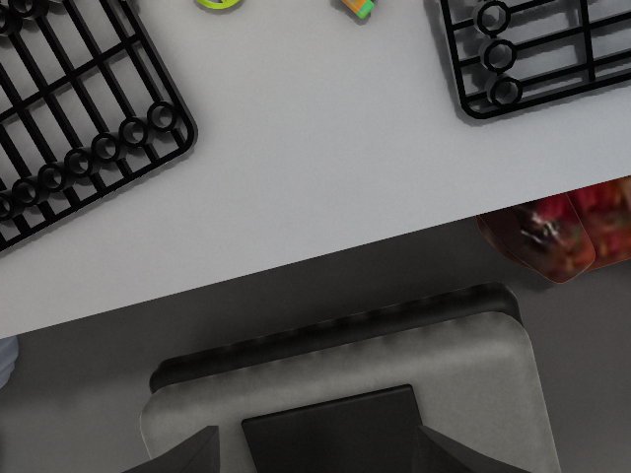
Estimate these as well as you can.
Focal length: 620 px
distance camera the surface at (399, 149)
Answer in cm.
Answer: About 27.4 centimetres
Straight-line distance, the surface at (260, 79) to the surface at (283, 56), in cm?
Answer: About 1.4 centimetres
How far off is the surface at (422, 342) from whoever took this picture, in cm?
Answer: About 70.0 centimetres
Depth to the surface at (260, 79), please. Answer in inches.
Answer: About 10.7 inches
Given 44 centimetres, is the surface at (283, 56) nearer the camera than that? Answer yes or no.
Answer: Yes
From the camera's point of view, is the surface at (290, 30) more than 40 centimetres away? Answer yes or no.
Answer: No
